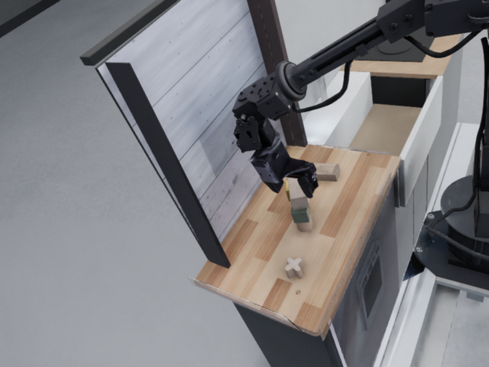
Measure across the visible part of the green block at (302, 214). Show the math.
True span ≈ 3.3 cm
Edges: (291, 214), (310, 214)
Span in pixels = 310 − 291 = 19 px
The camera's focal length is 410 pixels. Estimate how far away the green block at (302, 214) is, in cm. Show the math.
Distance from the camera = focal length × true span / span in pixels = 410 × 3.3 / 19 = 71.2 cm
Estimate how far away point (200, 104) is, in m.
0.637
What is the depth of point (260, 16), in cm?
70.0
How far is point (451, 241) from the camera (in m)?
0.498
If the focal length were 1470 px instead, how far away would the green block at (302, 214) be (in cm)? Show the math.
Distance from the camera = focal length × true span / span in pixels = 1470 × 3.3 / 19 = 255.3 cm
